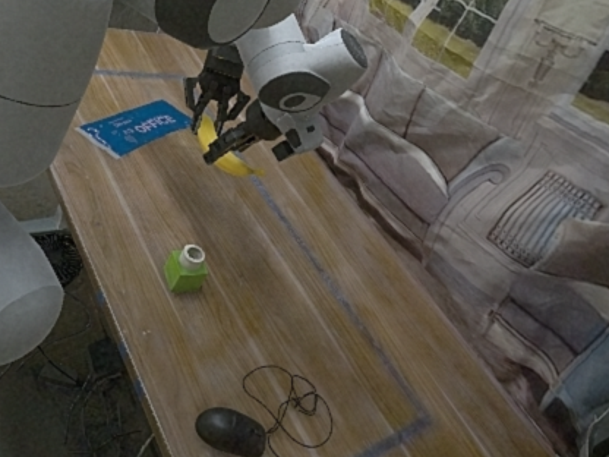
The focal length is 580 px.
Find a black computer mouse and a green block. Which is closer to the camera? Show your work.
Black computer mouse: at (223, 422), depth: about 84.8 cm
Green block: at (182, 276), depth: about 100.6 cm
Depths: 84.8 < 100.6
Answer: black computer mouse
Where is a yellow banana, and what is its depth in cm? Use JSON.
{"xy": [229, 163], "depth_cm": 104.4}
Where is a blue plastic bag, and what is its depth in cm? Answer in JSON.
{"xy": [135, 131], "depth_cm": 132.7}
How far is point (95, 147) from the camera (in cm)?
123.8
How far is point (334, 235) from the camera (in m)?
1.363
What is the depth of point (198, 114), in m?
1.093
